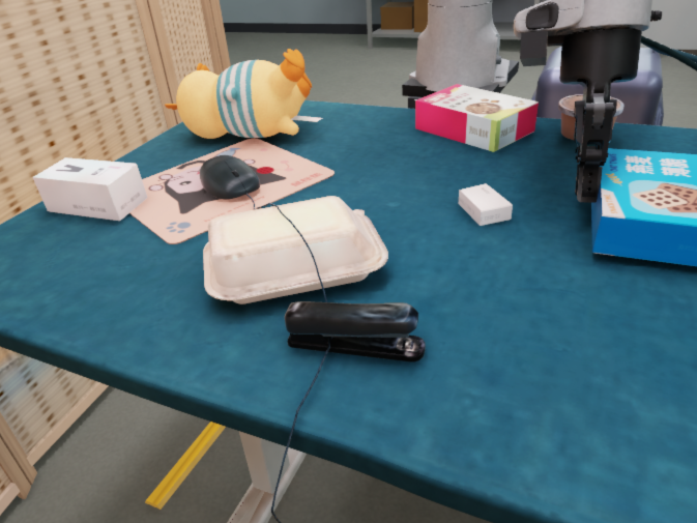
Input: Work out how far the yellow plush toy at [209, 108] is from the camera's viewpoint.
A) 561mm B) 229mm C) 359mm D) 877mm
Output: D
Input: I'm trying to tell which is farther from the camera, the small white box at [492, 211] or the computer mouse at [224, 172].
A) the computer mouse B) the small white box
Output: A
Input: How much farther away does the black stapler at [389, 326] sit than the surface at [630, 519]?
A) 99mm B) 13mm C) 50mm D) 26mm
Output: A
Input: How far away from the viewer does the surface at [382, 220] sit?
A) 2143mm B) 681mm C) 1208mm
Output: B
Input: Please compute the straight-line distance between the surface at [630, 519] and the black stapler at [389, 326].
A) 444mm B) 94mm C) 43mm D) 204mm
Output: D
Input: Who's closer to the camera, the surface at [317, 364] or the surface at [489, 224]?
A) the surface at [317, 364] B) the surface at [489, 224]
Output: A
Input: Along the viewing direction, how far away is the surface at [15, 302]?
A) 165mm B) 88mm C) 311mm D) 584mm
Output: D
